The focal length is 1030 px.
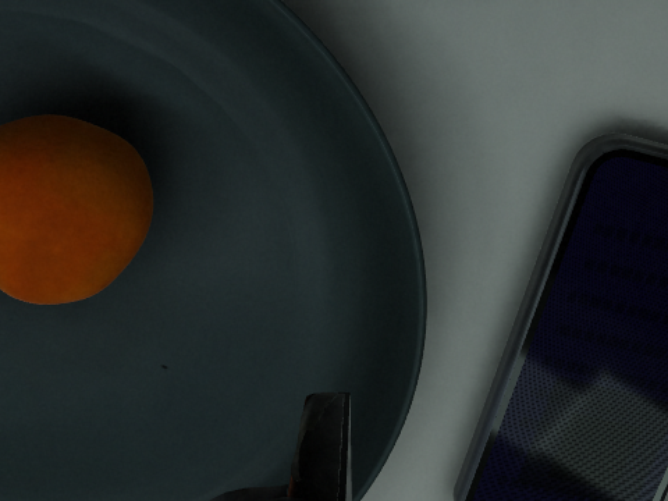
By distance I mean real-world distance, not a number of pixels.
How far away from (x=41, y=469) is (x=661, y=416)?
0.216 meters

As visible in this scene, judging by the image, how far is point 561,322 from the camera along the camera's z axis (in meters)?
0.336

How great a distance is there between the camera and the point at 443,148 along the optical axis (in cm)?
32.5

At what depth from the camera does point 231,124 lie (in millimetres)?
316

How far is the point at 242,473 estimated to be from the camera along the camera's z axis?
36.4 centimetres

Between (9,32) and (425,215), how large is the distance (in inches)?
5.48

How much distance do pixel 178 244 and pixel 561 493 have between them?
0.159m

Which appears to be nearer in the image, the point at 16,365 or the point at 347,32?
the point at 347,32

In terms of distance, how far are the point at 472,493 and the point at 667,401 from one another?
0.074 meters

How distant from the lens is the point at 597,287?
33.1 cm

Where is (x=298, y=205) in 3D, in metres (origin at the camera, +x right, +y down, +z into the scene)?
(-0.011, -0.014, 0.326)

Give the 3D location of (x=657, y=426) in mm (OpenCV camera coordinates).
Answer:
(110, 60, 351)

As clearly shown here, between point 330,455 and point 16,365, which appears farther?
point 16,365

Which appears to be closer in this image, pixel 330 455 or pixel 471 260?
pixel 330 455

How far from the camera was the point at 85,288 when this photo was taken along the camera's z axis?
29.3 centimetres

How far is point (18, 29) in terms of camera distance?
0.998 ft

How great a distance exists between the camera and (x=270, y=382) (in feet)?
1.152
